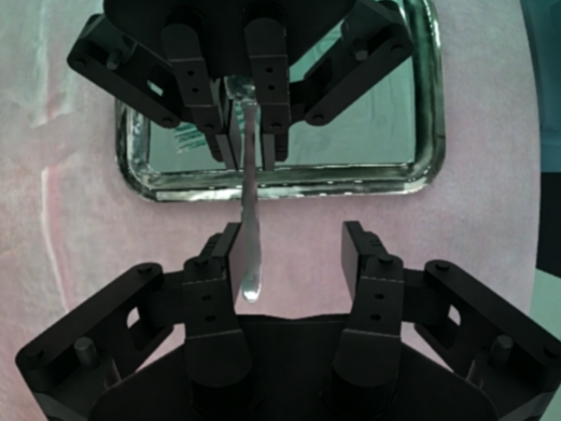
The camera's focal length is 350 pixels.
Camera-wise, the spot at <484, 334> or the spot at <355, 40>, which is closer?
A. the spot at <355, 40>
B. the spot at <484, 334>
B. the spot at <484, 334>
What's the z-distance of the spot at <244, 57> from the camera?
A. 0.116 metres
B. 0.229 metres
A. 0.116 metres
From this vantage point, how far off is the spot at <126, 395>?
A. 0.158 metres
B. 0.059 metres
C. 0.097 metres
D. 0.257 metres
B. 0.059 metres
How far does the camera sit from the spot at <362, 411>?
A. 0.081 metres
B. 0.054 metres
B. 0.054 metres
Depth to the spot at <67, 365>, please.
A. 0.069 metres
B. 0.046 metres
A. 0.069 metres
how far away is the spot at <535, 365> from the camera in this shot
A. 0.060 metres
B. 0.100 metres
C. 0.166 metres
A. 0.060 metres
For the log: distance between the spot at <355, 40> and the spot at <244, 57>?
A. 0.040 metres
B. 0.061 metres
A. 0.040 metres
